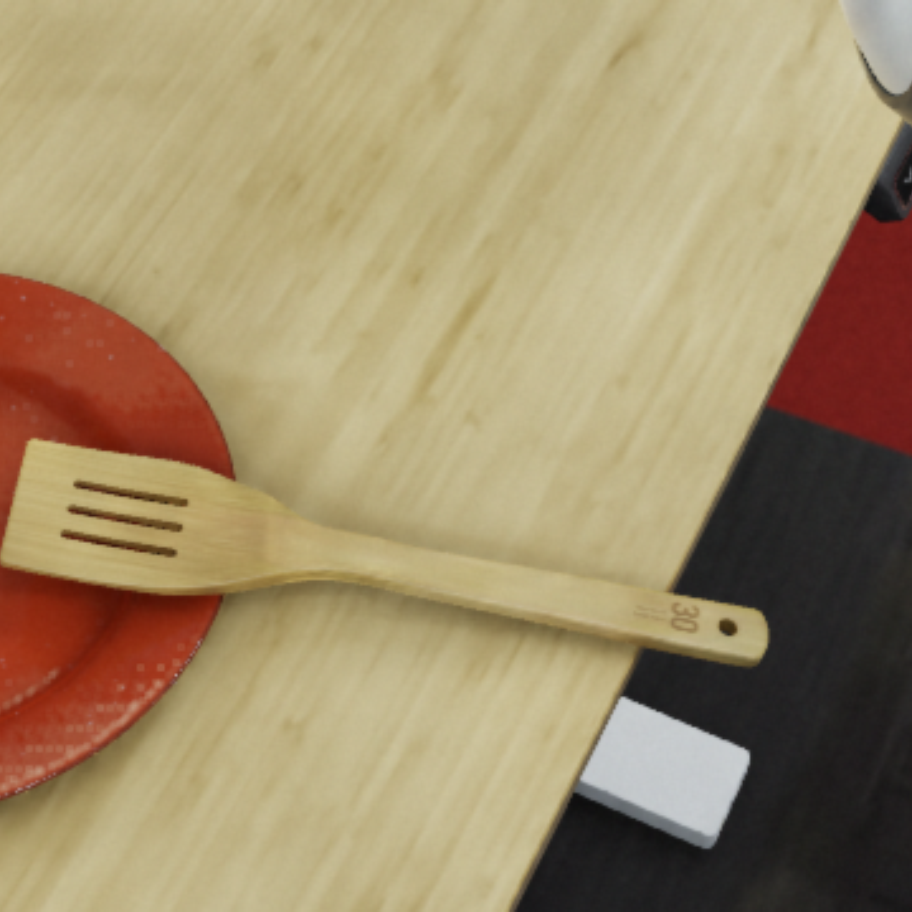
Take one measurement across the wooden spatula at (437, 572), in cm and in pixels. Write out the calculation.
Real size: about 29.9 cm
Edge pixels: (13, 502), (767, 628)
Size in the image = sqrt((767 - 13)^2 + (628 - 502)^2) = 764 px
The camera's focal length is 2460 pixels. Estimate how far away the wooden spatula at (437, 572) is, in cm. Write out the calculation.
Depth = focal length * real size / size in the image = 2460 * 29.9 / 764 = 96.3 cm
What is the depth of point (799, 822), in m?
1.80
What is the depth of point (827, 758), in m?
1.83
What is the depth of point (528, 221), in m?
1.09
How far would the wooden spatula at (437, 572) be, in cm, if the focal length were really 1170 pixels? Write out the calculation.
Depth = focal length * real size / size in the image = 1170 * 29.9 / 764 = 45.8 cm
